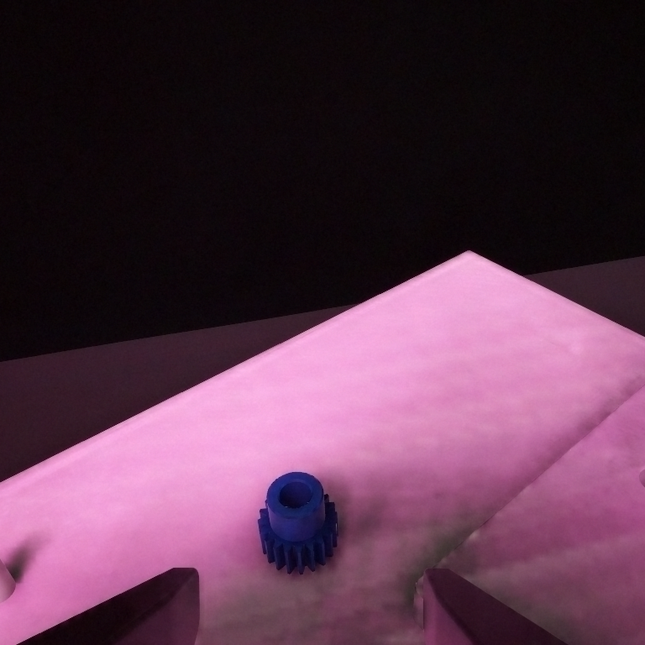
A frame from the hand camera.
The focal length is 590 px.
The spot at (503, 311) is positioned to the gripper's right.
Among the spot at (27, 401) and the small blue gear, the end effector's fingertips are closer to the small blue gear.
To point right at the spot at (503, 311), the image-frame shift for the gripper is up.
The approach-axis offset between the TCP and the spot at (503, 311) is 15.9 cm.
